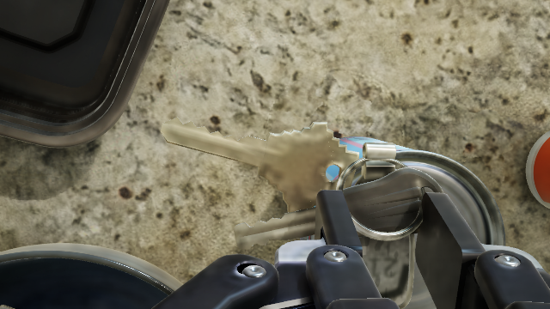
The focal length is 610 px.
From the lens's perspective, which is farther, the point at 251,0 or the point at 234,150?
the point at 251,0

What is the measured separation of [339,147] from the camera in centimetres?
17.7

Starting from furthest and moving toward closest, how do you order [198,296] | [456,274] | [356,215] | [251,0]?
[251,0] > [356,215] > [456,274] > [198,296]

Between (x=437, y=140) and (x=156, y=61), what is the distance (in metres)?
0.162

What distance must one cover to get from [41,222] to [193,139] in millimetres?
197

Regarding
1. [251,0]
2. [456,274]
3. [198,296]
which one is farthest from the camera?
[251,0]

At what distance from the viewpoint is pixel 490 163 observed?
34.2 centimetres

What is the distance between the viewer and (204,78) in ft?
1.082

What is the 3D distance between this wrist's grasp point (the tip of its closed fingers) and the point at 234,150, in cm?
4.7

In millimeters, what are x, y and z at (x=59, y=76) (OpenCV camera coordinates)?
(-115, -42, 324)

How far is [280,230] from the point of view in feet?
0.569

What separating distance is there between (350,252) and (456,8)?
24.6 centimetres

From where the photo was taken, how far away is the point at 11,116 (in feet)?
0.948

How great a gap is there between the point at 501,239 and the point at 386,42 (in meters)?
0.142

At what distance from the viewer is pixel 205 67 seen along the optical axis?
1.081 feet

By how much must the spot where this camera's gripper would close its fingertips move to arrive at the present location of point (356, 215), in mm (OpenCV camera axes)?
(-7, -3, 0)

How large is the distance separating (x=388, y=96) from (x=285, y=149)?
0.574 feet

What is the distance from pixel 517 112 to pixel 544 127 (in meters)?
0.018

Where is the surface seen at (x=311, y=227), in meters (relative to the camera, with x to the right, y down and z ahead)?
(0.010, 0.021, 0.173)

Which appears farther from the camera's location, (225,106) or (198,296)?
(225,106)

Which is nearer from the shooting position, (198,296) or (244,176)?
(198,296)

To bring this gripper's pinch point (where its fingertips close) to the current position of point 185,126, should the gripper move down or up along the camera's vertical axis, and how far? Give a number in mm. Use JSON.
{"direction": "up", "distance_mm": 28}

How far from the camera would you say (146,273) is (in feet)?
0.887

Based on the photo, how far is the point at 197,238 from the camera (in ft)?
1.106

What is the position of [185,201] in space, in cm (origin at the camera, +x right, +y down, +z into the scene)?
(-5.0, 2.6, 33.5)

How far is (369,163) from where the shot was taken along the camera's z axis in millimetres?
176

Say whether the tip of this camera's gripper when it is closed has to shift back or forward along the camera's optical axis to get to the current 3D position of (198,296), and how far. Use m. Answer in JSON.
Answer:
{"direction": "back", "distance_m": 0.063}
